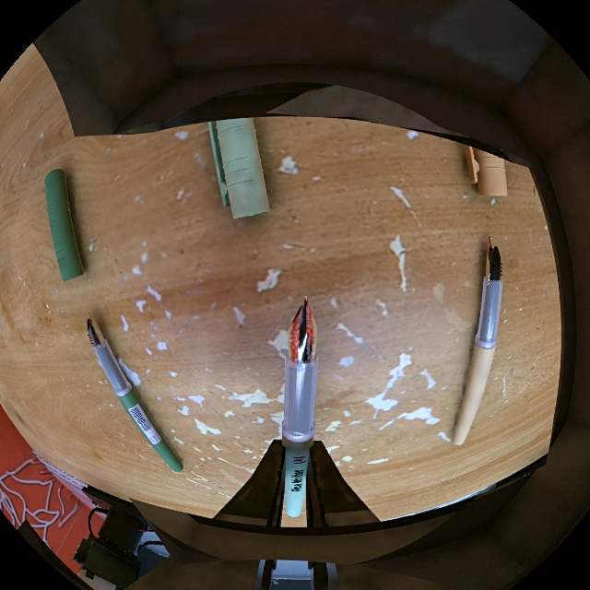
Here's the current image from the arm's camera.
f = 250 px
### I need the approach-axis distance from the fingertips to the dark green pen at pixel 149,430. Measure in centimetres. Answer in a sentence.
Looking down the gripper's axis, the fingertips are behind the dark green pen at pixel 149,430 by 2.4cm.

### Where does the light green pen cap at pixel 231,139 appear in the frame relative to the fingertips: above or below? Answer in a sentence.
In the frame, the light green pen cap at pixel 231,139 is above the fingertips.

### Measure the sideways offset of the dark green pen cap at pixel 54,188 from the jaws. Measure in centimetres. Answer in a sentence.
The arm's lateral step to align the jaws with the dark green pen cap at pixel 54,188 is 11.8cm to the left.

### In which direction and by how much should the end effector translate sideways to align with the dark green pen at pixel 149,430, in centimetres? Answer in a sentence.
The sideways correction needed to align the end effector with the dark green pen at pixel 149,430 is 9.2cm to the left.

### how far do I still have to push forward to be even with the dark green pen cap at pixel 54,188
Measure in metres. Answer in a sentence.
Counting only the direction the gripper points, the dark green pen cap at pixel 54,188 is ahead of the jaw tips by 0.018m.

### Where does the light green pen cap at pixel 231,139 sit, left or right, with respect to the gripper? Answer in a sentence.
In the photo, the light green pen cap at pixel 231,139 is found to the left of the gripper.

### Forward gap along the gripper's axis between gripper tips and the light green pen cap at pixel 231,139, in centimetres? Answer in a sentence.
The light green pen cap at pixel 231,139 lies ahead of the gripper tips, along the gripper axis, by 1.4cm.

